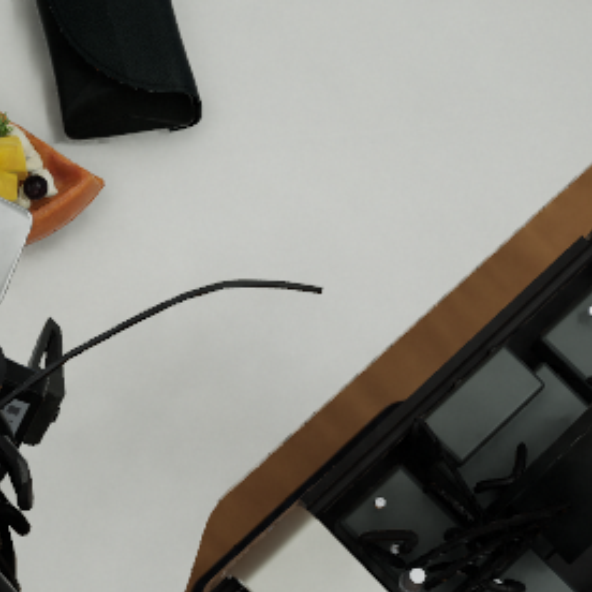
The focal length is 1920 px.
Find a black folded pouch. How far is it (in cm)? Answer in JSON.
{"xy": [138, 86], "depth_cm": 94.6}
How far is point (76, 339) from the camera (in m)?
0.96
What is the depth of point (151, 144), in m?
0.98
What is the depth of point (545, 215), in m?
1.70
